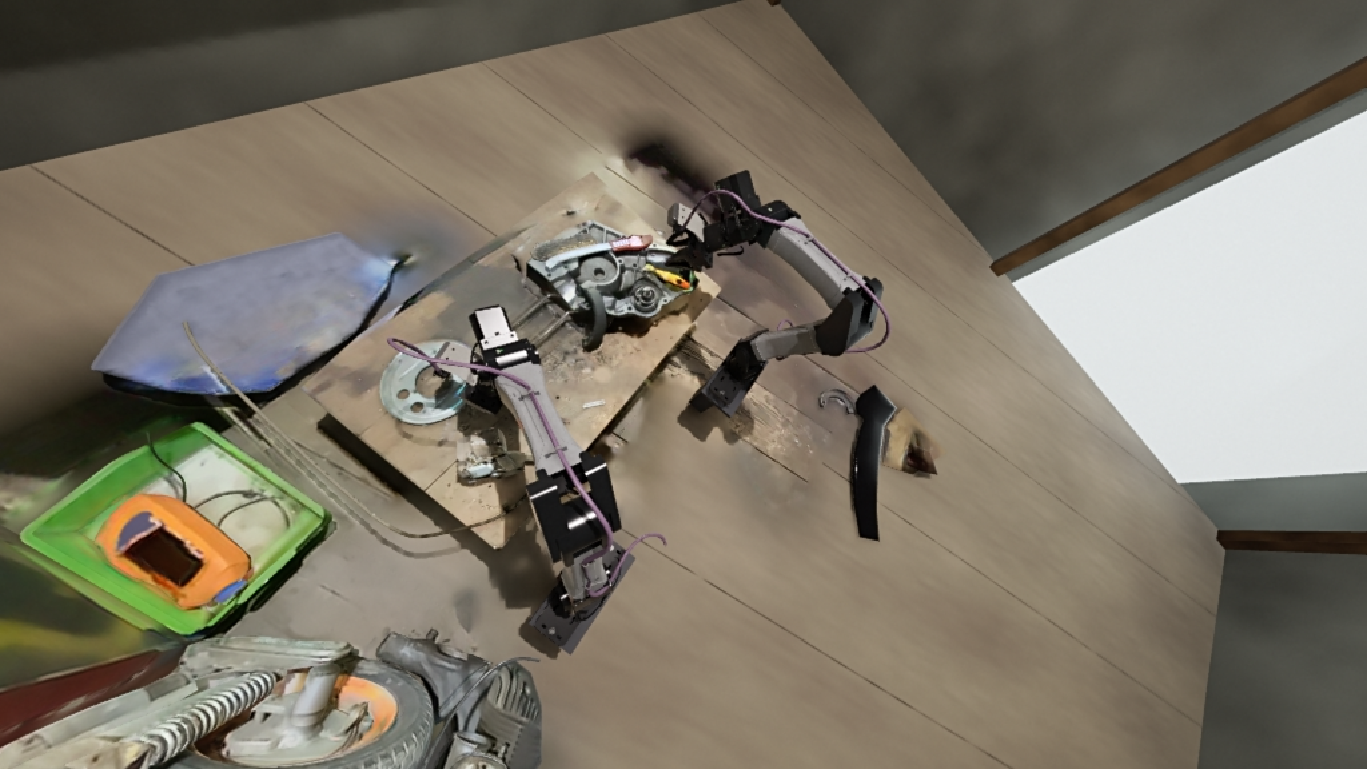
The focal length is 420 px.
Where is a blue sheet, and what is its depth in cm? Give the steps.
Pixel: (305, 314)
Opposite edges: (228, 257), (259, 392)
Size in the image = √((259 − 228)² + (392 − 257)²) = 139 px
Actual size ≈ 31.3 cm
Depth = focal length × actual size / size in the image = 420 × 31.3 / 139 = 94.6 cm
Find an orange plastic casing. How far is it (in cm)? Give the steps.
Pixel: (179, 544)
Opposite edges: (115, 511), (230, 585)
Size in the image = √((230 − 115)² + (585 − 511)²) = 137 px
Actual size ≈ 25.2 cm
Depth = focal length × actual size / size in the image = 420 × 25.2 / 137 = 77.3 cm
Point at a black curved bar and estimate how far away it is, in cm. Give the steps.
Pixel: (868, 438)
Opposite edges: (858, 535), (878, 387)
Size in the image = √((878 − 858)² + (535 − 387)²) = 149 px
Actual size ≈ 56.4 cm
Depth = focal length × actual size / size in the image = 420 × 56.4 / 149 = 159.0 cm
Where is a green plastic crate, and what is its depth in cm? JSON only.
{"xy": [299, 514], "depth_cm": 92.5}
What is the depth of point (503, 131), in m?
1.42
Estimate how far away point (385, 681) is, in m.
0.83
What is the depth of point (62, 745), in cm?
48.3
